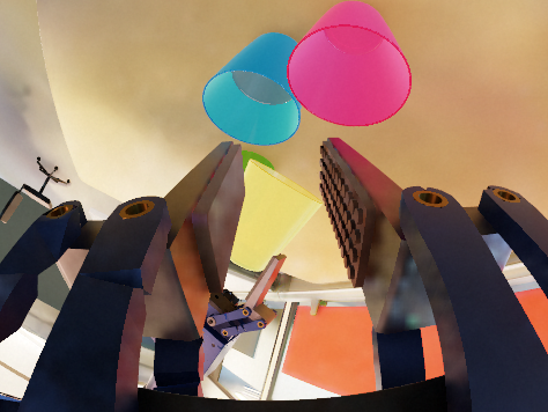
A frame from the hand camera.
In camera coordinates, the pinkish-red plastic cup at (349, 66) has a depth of 8 inches.
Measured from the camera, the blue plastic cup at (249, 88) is 9 inches away.
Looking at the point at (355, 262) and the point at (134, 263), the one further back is the point at (355, 262).
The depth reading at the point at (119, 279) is 1 inch.
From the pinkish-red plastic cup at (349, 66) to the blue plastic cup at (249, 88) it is 4 inches.
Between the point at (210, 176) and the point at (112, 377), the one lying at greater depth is the point at (210, 176).
